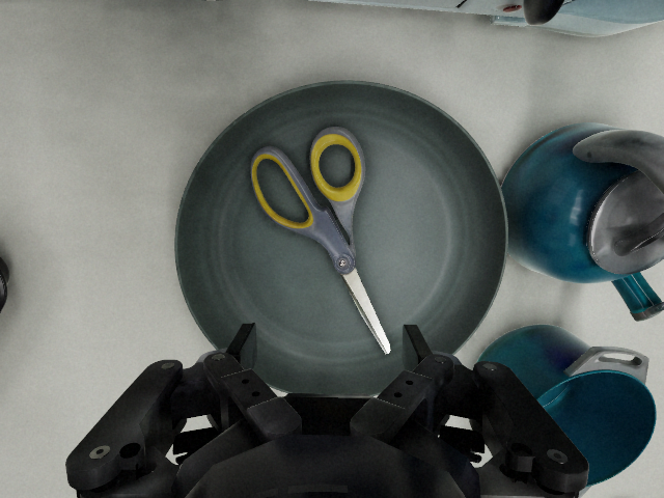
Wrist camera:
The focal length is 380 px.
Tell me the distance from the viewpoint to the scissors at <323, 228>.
Around 29.9 cm.
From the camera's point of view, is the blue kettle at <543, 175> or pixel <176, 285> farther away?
Pixel <176, 285>.
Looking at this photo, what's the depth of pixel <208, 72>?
Around 27.7 cm.
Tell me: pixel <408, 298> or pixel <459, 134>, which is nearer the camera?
Pixel <459, 134>.
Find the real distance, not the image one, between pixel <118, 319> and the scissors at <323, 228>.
Around 19.5 cm.
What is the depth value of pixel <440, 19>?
Around 27.6 cm.
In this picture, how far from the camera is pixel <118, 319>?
Around 33.0 cm.
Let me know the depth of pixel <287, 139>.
Around 28.9 cm.
